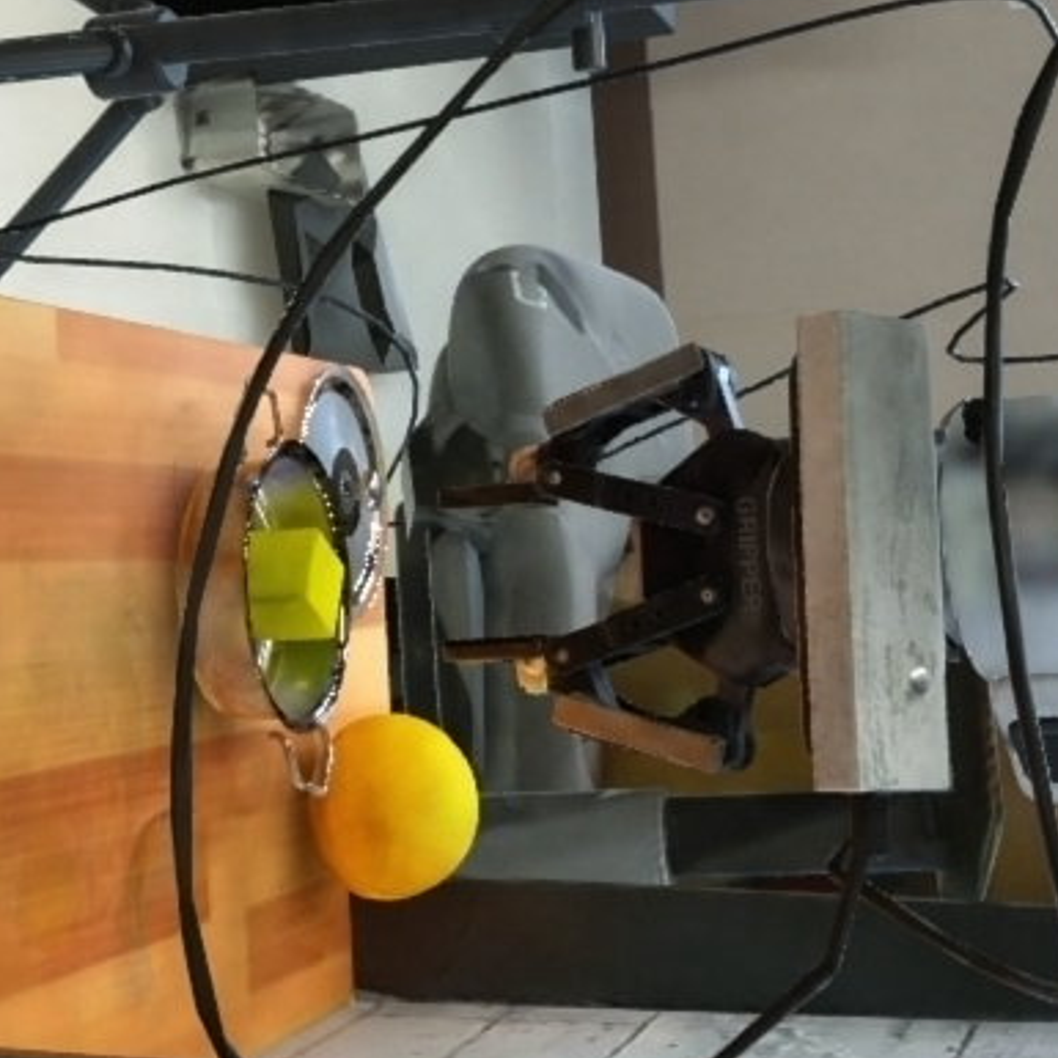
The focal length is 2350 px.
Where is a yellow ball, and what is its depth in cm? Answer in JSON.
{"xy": [397, 784], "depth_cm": 84.6}
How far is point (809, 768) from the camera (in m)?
1.445
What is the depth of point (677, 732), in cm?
75.0
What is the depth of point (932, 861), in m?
1.290
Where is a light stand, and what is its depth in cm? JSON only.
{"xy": [144, 70], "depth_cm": 119.9}
